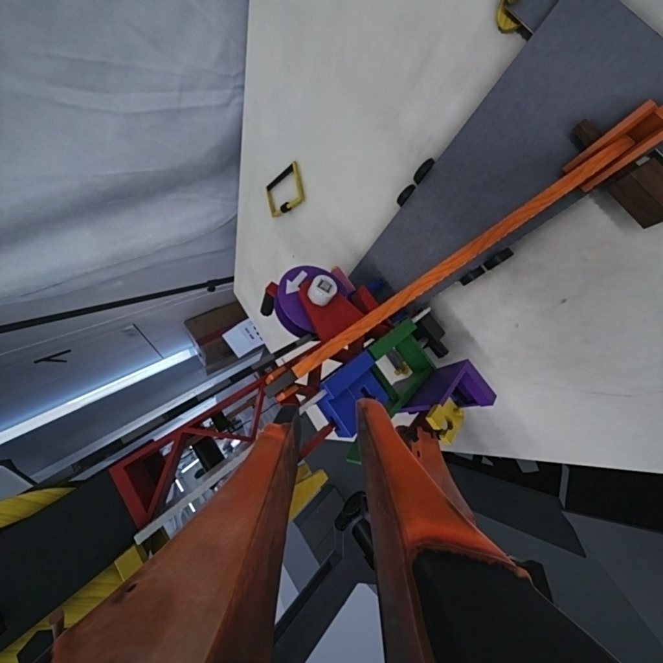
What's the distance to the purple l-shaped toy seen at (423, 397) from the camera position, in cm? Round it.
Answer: Approx. 18 cm.
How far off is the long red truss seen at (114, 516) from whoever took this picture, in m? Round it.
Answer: Approx. 0.09 m.
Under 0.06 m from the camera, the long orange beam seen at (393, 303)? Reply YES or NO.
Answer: NO.
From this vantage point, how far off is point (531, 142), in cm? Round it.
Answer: Approx. 15 cm.
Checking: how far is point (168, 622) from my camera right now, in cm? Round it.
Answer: Approx. 3 cm.
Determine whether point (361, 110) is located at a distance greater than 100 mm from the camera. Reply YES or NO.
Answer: YES.
